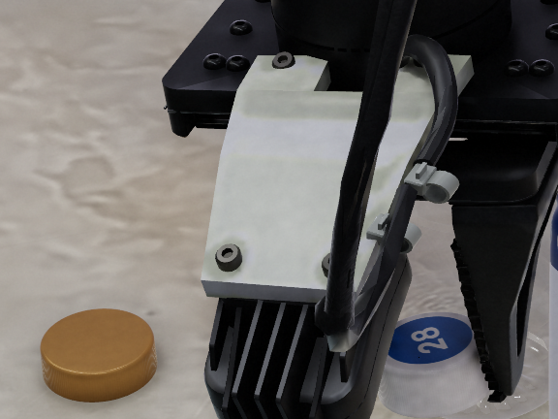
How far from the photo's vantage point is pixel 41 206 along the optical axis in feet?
2.813

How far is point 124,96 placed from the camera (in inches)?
36.58

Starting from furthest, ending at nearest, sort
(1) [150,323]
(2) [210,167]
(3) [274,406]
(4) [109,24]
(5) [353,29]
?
1. (4) [109,24]
2. (2) [210,167]
3. (1) [150,323]
4. (5) [353,29]
5. (3) [274,406]

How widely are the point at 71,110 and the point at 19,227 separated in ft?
0.301

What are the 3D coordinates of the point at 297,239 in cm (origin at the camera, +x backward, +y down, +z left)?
(-45.9, 0.6, -0.4)

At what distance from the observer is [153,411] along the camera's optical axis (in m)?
0.741

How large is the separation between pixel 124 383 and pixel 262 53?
247 millimetres

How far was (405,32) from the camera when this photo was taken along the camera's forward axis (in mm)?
360

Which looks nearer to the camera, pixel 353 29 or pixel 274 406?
pixel 274 406

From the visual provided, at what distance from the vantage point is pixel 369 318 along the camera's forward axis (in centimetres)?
43.2

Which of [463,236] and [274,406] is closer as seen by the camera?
[274,406]

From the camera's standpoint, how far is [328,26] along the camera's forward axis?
19.51 inches

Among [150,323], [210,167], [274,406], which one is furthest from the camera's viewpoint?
[210,167]

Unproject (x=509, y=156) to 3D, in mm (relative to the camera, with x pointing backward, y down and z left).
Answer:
(-505, -12, -53)

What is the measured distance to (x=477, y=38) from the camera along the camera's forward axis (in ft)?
1.641

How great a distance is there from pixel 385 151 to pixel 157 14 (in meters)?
0.538

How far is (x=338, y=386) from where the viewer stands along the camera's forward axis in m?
0.452

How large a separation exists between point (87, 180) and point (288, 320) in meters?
0.422

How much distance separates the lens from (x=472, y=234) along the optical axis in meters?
0.507

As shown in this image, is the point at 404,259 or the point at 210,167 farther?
the point at 210,167

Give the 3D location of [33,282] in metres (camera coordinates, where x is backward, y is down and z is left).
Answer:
(-0.812, 0.027, 0.091)

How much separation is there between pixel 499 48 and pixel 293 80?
0.050 m

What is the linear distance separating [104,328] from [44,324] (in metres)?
0.035
